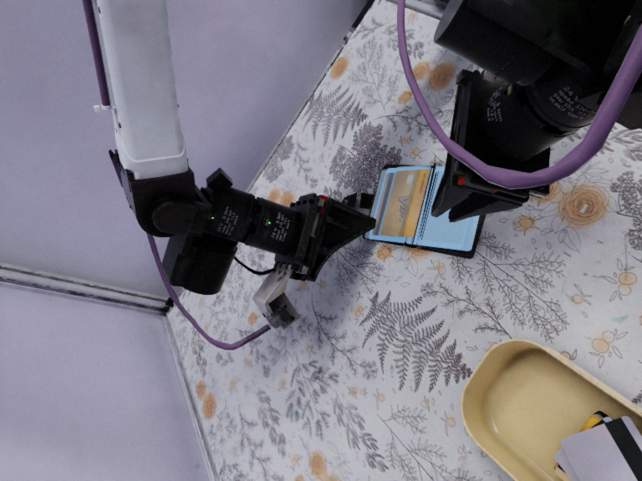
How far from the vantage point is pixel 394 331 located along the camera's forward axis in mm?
531

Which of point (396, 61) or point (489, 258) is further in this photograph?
point (396, 61)

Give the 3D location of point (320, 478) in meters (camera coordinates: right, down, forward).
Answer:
(-0.001, 0.286, 0.545)

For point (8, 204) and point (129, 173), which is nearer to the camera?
point (129, 173)

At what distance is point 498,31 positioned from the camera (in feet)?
0.825

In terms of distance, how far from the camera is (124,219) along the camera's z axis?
0.843 meters

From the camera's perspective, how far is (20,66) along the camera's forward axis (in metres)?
0.638

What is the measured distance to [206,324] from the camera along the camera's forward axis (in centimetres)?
81.3

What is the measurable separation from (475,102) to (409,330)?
0.267 m

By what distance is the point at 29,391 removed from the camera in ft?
2.133

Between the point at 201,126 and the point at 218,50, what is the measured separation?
0.438 feet

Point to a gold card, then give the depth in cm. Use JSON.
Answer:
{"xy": [415, 199], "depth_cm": 54.4}

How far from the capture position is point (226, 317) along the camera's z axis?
776mm

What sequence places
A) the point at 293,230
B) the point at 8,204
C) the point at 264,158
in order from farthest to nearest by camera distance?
1. the point at 264,158
2. the point at 8,204
3. the point at 293,230

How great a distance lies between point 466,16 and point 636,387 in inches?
12.34

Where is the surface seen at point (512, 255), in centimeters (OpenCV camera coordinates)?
(19.4, 1.5, 45.8)

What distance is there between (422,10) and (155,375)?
74.8 cm

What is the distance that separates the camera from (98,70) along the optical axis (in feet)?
1.230
